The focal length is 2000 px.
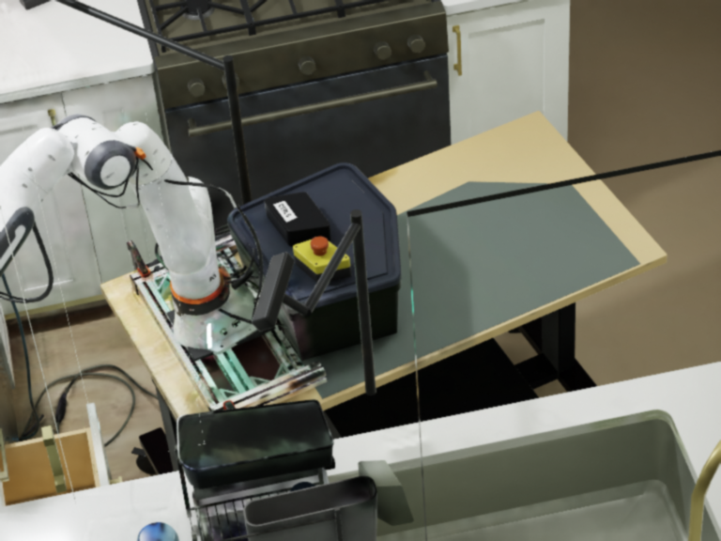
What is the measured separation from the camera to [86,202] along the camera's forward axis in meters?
5.38

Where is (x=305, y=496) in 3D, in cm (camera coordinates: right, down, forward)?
(-10.5, 43.3, 382.8)

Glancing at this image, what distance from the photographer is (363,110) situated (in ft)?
17.38

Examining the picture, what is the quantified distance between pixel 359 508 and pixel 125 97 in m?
1.75

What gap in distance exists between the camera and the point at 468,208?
16.089 feet

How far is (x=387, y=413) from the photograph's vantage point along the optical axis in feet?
16.79

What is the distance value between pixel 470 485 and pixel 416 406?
3.021 ft

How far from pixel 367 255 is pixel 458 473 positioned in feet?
2.01

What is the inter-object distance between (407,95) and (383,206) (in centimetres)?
72.6

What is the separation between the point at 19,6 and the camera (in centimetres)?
529.3

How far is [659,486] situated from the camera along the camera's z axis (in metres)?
4.33

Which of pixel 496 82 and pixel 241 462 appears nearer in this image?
pixel 241 462

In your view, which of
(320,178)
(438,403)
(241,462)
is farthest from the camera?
(438,403)

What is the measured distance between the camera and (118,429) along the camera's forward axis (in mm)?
5433

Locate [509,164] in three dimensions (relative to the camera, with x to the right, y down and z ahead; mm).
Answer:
(373, -265, 5004)

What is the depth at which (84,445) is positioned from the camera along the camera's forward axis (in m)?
4.64

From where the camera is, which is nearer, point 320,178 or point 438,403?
point 320,178
